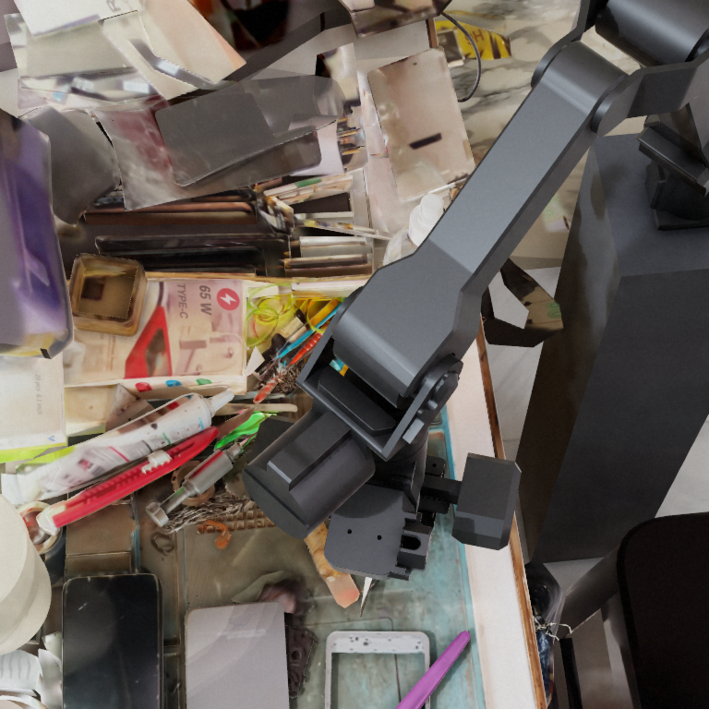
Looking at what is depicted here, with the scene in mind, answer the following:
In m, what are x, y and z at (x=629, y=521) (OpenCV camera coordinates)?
(0.337, 0.204, 1.712)

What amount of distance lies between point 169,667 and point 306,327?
11.29 inches

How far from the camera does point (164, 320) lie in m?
1.091

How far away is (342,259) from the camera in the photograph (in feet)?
3.592

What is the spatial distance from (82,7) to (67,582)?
0.473 meters

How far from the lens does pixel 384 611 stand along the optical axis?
102.5 centimetres

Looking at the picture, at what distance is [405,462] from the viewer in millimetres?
905

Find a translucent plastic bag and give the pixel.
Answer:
(149, 163)

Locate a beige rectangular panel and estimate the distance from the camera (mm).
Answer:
[433, 126], 1138 mm

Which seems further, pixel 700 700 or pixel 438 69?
pixel 700 700

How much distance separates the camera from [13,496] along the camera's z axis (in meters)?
1.066

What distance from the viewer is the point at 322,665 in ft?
3.308

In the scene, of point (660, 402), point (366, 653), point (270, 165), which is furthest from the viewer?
point (660, 402)

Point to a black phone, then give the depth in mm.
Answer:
(110, 641), 999 mm

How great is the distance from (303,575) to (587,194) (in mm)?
449

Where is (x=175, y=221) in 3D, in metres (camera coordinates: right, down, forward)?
(-0.143, -0.107, 1.117)

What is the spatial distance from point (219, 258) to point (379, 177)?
5.77 inches

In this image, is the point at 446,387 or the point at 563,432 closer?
the point at 446,387

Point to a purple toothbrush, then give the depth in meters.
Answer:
(416, 698), 0.982 meters

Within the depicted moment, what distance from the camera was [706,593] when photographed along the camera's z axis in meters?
1.360

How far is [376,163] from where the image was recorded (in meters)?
1.132
